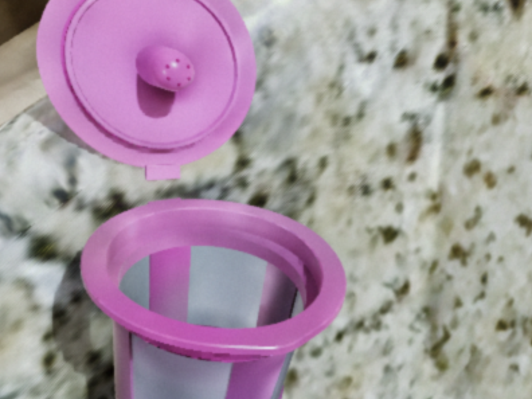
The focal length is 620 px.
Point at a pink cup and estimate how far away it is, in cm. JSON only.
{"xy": [171, 270], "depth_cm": 14.5}
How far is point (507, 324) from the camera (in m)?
0.20
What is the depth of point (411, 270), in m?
0.18
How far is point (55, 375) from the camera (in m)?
0.14
